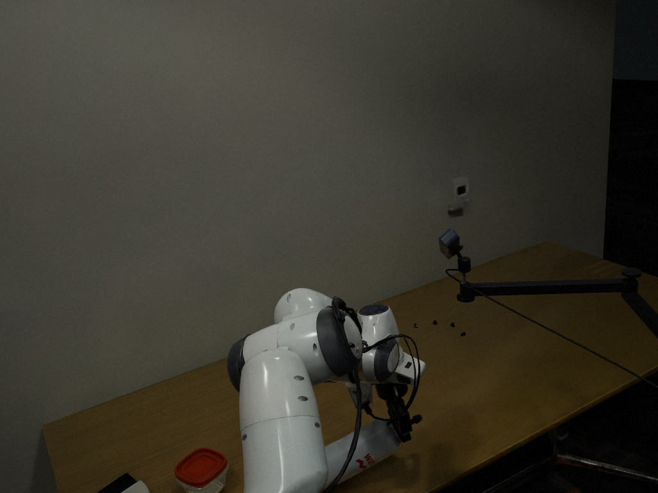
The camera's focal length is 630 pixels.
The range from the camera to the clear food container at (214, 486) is one hundred fifty-two centimetres.
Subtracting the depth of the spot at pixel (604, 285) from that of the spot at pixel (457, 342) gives eighty-three centimetres.
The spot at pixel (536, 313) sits two hundred twenty-three centimetres from the camera.
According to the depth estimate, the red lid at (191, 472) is one hundred fifty-three centimetres from the camera.
